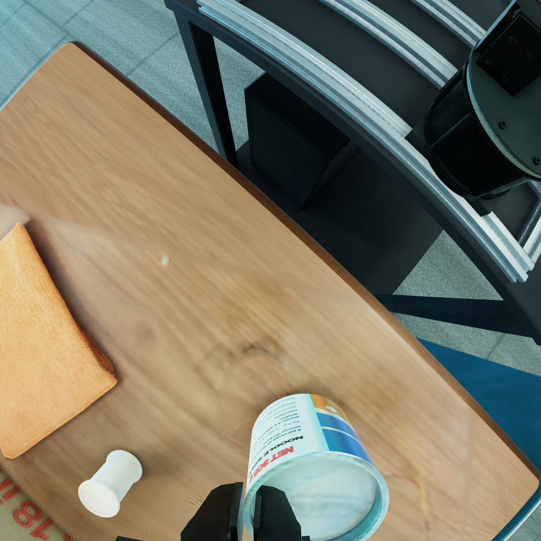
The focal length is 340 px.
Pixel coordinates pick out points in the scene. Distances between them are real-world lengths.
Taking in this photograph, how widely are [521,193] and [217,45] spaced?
105.4 cm

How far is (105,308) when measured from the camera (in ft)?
0.708

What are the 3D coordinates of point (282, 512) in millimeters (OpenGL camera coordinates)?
(5, -94, -109)

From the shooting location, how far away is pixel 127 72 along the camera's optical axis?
0.940m

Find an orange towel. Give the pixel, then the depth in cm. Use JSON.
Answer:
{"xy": [34, 378], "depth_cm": 20.4}

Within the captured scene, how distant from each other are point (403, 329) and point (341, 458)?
0.124 m

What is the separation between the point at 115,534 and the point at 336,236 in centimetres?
70.7

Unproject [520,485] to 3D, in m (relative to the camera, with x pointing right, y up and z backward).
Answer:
(0.236, -0.204, -0.215)

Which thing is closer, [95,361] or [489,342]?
[95,361]

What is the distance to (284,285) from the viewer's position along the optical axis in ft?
0.719

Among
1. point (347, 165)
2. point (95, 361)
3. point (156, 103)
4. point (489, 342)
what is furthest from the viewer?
point (489, 342)

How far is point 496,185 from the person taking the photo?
181 mm

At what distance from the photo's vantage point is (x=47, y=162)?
8.64 inches

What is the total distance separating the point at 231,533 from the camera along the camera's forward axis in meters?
0.098

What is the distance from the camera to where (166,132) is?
22.2cm

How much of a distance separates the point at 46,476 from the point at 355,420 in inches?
10.15

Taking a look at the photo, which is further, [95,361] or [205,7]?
[205,7]

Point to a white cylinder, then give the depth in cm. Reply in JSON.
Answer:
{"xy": [106, 497], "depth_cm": 16.3}

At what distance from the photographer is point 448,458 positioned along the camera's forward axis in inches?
8.49
